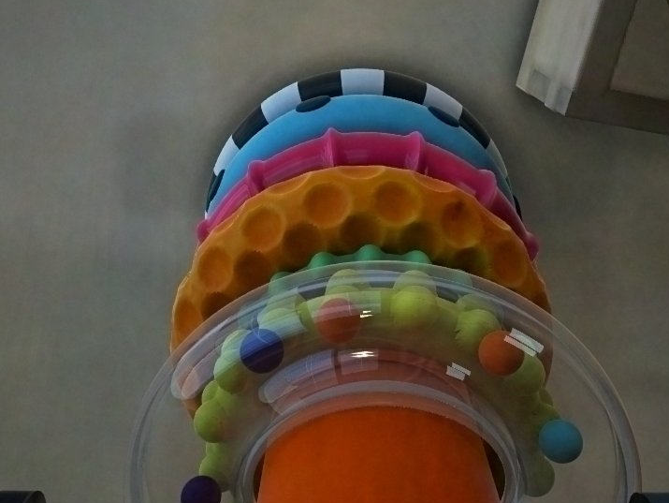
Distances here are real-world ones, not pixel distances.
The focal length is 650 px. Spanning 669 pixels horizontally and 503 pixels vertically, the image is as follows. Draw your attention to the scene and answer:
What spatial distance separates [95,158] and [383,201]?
0.140m

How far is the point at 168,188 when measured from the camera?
0.234 metres

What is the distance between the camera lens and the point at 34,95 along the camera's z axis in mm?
222

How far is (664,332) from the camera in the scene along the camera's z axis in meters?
0.256

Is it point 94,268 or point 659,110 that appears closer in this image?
point 659,110

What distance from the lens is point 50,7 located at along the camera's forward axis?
0.210m

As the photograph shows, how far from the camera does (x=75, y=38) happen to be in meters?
0.214

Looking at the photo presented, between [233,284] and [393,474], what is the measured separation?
0.060 m

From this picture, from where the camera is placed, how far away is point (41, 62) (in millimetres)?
217

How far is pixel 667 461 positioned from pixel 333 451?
0.247 metres

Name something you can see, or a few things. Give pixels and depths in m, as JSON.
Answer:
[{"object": "clear ring", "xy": [539, 375], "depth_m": 0.087}]

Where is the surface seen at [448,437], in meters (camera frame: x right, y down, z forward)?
(0.017, 0.028, 0.098)

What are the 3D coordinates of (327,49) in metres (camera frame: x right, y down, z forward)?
(-0.002, -0.067, 0.214)

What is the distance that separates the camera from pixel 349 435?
9.5 centimetres

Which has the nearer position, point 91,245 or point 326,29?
point 326,29

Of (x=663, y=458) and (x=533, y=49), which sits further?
(x=663, y=458)

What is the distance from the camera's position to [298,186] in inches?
5.32

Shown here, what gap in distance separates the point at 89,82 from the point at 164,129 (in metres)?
0.029
